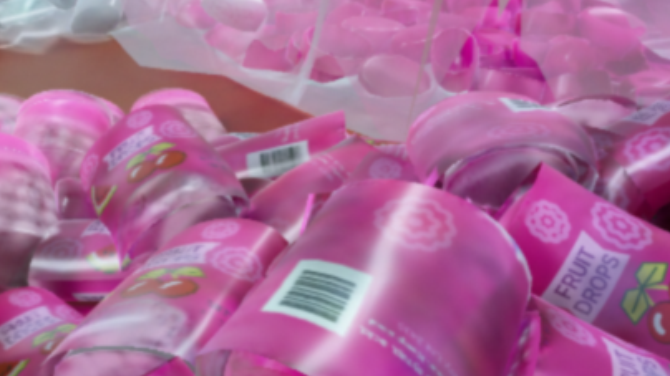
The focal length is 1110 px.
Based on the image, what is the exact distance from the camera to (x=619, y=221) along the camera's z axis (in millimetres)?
244

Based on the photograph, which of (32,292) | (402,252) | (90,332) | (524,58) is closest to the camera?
(402,252)

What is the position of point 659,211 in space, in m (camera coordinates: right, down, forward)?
(0.083, 0.006, 0.286)

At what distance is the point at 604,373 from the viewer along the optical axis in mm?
200

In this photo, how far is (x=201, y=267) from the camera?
0.279 meters

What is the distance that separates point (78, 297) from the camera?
13.78 inches

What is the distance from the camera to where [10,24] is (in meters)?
0.672

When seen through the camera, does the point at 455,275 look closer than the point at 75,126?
Yes

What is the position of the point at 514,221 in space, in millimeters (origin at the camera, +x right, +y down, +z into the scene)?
(38, 7, 237)

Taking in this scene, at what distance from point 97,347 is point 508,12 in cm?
41.2

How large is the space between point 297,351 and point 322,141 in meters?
0.225

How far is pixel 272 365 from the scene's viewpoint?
16.6 centimetres

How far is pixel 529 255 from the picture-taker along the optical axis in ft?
0.773

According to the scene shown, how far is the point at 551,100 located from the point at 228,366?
0.386 meters

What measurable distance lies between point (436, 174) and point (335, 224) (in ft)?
0.263

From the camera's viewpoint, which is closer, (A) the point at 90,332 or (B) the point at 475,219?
(B) the point at 475,219

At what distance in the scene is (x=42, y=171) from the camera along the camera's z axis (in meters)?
0.394

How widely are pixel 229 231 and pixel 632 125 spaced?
11.0 centimetres

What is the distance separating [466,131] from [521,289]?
0.088 meters

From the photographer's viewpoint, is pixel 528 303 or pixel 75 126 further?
pixel 75 126

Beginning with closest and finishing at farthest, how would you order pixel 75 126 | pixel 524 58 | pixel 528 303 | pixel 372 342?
1. pixel 372 342
2. pixel 528 303
3. pixel 75 126
4. pixel 524 58

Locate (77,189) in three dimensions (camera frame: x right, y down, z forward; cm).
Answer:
(-9.0, 0.1, 38.6)

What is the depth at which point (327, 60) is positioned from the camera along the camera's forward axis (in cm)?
55.5
